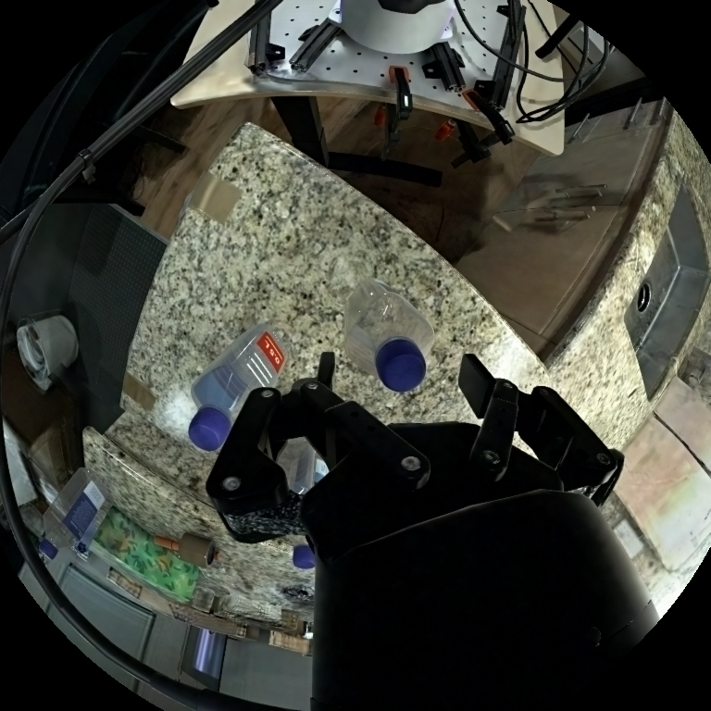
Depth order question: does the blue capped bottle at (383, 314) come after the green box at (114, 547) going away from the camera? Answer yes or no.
No.
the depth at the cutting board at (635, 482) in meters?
Roughly 0.420 meters.
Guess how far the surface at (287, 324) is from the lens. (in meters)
Roughly 0.335 meters.
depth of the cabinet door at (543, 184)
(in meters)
Roughly 0.693 meters.
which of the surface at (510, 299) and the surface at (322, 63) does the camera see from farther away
The surface at (510, 299).
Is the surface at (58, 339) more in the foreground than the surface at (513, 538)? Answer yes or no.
No.
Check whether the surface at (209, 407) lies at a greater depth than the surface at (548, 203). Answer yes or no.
No.
